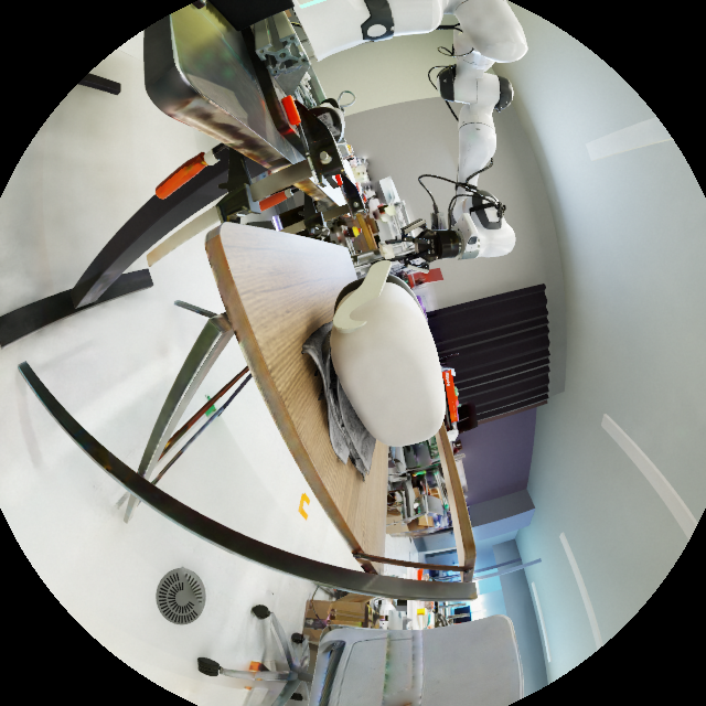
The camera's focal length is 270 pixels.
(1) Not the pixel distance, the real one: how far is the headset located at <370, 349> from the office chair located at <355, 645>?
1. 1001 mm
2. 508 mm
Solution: 1
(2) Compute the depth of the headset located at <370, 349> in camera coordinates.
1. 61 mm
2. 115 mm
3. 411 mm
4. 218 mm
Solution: 4
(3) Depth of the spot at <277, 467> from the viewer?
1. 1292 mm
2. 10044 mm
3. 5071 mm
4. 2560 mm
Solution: 1
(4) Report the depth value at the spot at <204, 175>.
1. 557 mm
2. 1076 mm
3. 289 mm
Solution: 3
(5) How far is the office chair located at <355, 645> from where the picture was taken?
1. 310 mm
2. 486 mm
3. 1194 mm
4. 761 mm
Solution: 2
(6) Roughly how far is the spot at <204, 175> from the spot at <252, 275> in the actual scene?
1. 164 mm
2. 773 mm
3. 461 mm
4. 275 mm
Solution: 4
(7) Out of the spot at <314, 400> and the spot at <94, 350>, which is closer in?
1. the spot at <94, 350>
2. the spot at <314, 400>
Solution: 2
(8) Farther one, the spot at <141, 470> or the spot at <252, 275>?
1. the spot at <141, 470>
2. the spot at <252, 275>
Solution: 1
